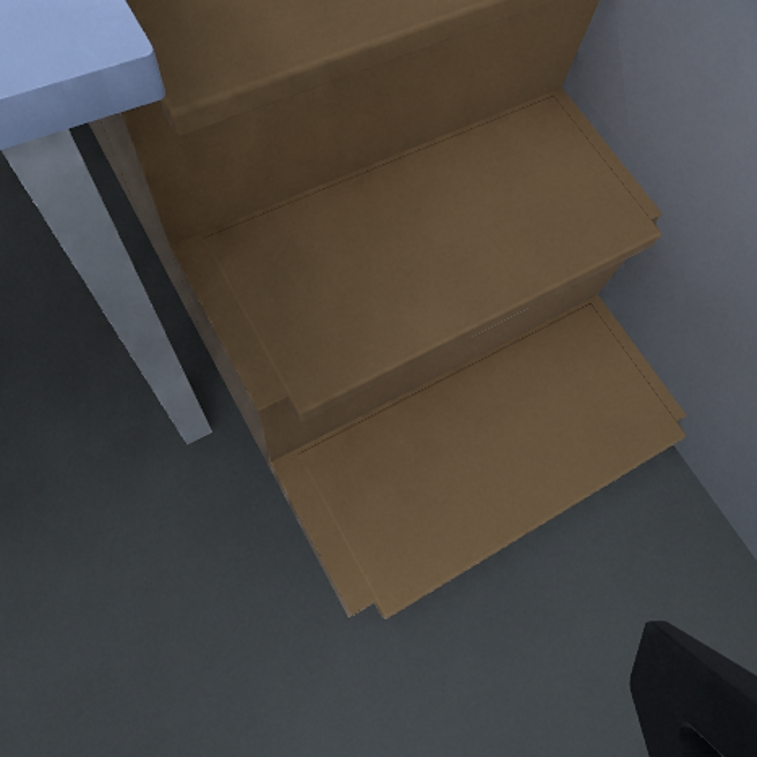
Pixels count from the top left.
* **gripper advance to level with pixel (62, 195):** 39.9 cm
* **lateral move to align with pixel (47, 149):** left by 17.2 cm
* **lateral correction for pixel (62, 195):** left
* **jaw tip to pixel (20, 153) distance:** 40.9 cm
